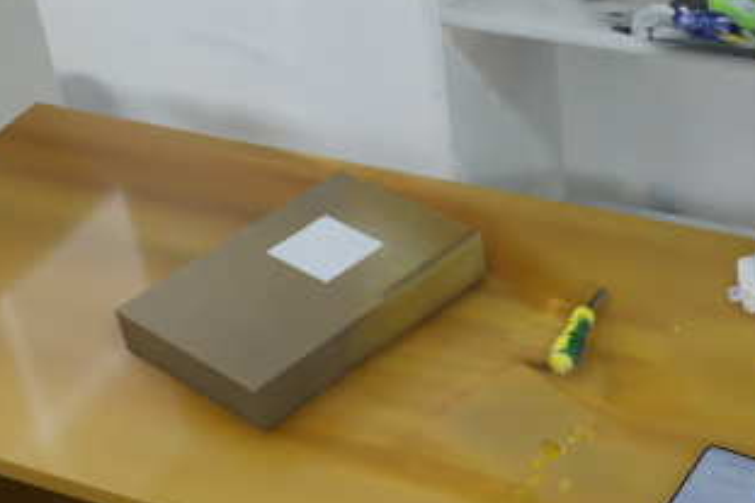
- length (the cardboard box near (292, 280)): 0.35 meters
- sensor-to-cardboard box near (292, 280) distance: 1.71 meters
